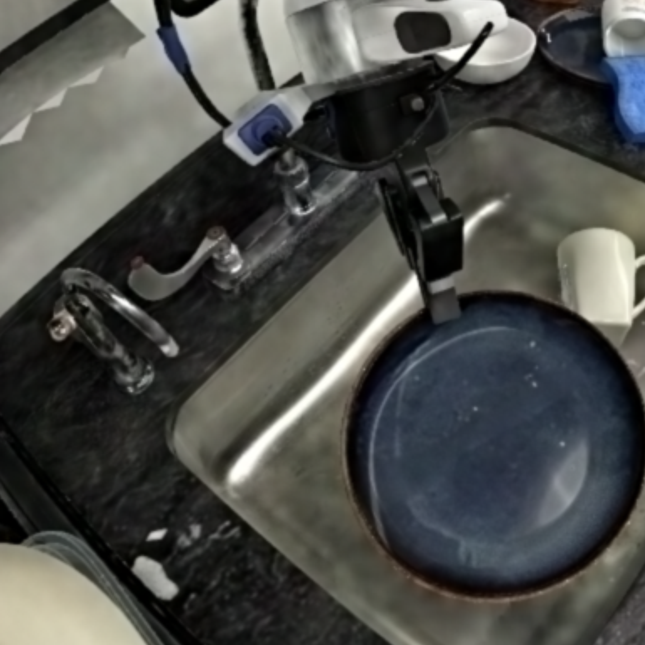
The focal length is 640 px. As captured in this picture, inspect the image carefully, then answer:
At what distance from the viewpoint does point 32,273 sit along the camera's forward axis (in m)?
0.537

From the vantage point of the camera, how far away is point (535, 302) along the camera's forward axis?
444 mm

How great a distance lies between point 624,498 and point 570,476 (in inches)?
1.67

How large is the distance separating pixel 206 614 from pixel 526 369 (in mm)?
298

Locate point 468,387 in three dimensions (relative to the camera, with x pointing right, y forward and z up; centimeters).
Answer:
(10.4, 44.4, -4.6)

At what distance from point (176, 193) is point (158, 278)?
0.356 feet

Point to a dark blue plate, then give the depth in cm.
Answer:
[520,471], 42.4 cm

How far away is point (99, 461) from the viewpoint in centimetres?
53.5

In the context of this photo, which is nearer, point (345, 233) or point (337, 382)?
point (345, 233)

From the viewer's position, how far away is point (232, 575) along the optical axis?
45.3cm

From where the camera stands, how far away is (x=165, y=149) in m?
0.586

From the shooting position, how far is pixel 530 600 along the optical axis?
0.522m

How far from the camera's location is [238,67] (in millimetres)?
602

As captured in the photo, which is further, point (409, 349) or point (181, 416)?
point (181, 416)

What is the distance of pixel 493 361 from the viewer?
448mm

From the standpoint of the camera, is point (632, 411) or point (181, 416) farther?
point (181, 416)

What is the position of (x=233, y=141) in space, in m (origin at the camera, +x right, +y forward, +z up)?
(-0.046, 0.318, 0.093)

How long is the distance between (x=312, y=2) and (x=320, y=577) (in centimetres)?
48.0
